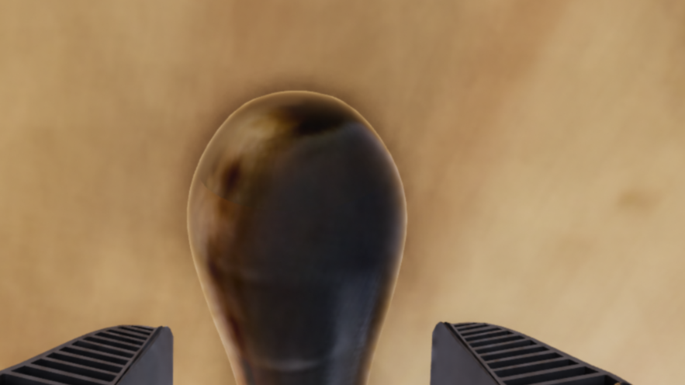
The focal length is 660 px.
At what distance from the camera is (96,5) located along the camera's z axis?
0.470 feet

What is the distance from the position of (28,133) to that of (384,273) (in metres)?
0.094

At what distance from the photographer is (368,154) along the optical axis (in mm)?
129

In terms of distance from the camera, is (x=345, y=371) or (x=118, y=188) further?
(x=118, y=188)

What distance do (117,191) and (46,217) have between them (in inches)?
0.83

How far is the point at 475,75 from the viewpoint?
0.157m

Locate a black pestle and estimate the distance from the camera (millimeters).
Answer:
(320, 204), 121 millimeters

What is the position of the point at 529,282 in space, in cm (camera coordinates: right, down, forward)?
(5.2, 2.5, 18.8)

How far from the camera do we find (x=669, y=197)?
0.177 metres

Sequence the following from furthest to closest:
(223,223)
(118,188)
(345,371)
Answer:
(118,188), (345,371), (223,223)

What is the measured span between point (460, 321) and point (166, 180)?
0.093 meters

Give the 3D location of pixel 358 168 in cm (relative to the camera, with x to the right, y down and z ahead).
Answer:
(0.3, -0.5, 12.6)

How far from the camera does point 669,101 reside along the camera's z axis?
6.46 inches

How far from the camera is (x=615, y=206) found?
17.8cm

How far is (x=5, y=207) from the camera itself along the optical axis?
16.7cm

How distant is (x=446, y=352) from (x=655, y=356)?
100 mm

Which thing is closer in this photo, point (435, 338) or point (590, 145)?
point (435, 338)

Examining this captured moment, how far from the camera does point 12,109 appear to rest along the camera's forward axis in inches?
6.06
